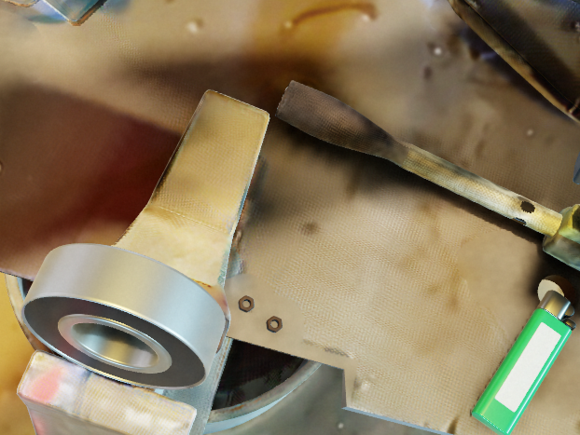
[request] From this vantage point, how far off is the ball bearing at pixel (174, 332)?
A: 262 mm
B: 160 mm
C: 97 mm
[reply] A
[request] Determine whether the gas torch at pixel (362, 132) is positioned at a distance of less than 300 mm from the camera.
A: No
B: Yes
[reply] A
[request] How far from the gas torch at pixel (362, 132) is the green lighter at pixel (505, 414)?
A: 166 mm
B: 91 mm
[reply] A
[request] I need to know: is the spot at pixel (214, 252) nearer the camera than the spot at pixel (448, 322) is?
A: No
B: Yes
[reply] B
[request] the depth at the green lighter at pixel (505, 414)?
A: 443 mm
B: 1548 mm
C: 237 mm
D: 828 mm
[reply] A
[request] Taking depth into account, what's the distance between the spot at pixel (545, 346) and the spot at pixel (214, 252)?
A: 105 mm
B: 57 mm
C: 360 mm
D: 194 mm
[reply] D
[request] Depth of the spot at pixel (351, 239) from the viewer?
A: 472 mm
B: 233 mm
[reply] A
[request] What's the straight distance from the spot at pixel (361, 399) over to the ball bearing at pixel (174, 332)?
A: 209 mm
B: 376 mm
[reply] A
